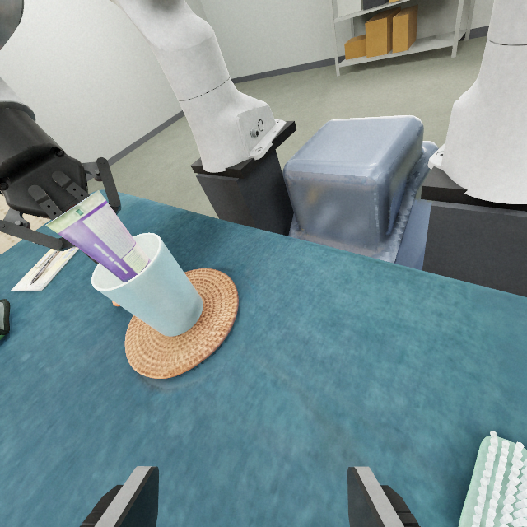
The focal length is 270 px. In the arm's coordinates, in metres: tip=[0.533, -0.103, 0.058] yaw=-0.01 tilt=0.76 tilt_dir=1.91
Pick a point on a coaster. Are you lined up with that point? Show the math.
Coaster: pixel (216, 299)
Where the gripper would land if lowered straight down: (318, 509)
Error right in the image ≈ -0.100 m
Error up in the image ≈ 0.198 m
Image right, in the arm's axes = (cos(yaw), sin(yaw)) = (cos(-0.01), sin(-0.01)) = (1.000, -0.010)
Image up, in the arm's axes = (-sin(yaw), cos(yaw)) = (0.010, 1.000)
Move = error right × image right + error up × image up = -0.100 × (1.000, -0.010) + 0.198 × (0.010, 1.000) = (-0.098, 0.199) m
Goal = tip + move = (0.533, -0.103) + (-0.098, 0.199) = (0.435, 0.096) m
Distance to move = √((-0.098)² + 0.199²) = 0.222 m
Lined up (within 0.02 m)? 0.222 ≥ 0.02, so no
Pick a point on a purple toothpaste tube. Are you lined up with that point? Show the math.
Purple toothpaste tube: pixel (101, 232)
Where the gripper would land if lowered straight down: (318, 509)
Error right in the image ≈ -0.149 m
Error up in the image ≈ 0.188 m
Image right, in the arm's axes = (cos(yaw), sin(yaw)) = (cos(-0.01), sin(-0.01)) = (1.000, -0.010)
Image up, in the arm's axes = (-sin(yaw), cos(yaw)) = (0.010, 1.000)
Move = error right × image right + error up × image up = -0.149 × (1.000, -0.010) + 0.188 × (0.010, 1.000) = (-0.147, 0.189) m
Goal = tip + move = (0.533, -0.103) + (-0.147, 0.189) = (0.386, 0.086) m
Distance to move = √((-0.147)² + 0.189²) = 0.239 m
Lined up (within 0.02 m)? 0.239 ≥ 0.02, so no
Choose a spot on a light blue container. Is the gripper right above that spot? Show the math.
Light blue container: pixel (153, 288)
Where the gripper would land if lowered straight down: (318, 509)
Error right in the image ≈ -0.123 m
Error up in the image ≈ 0.159 m
Image right, in the arm's axes = (cos(yaw), sin(yaw)) = (cos(-0.01), sin(-0.01)) = (1.000, -0.010)
Image up, in the arm's axes = (-sin(yaw), cos(yaw)) = (0.010, 1.000)
Move = error right × image right + error up × image up = -0.123 × (1.000, -0.010) + 0.159 × (0.010, 1.000) = (-0.121, 0.160) m
Goal = tip + move = (0.533, -0.103) + (-0.121, 0.160) = (0.412, 0.057) m
Distance to move = √((-0.121)² + 0.160²) = 0.201 m
Lined up (within 0.02 m)? 0.201 ≥ 0.02, so no
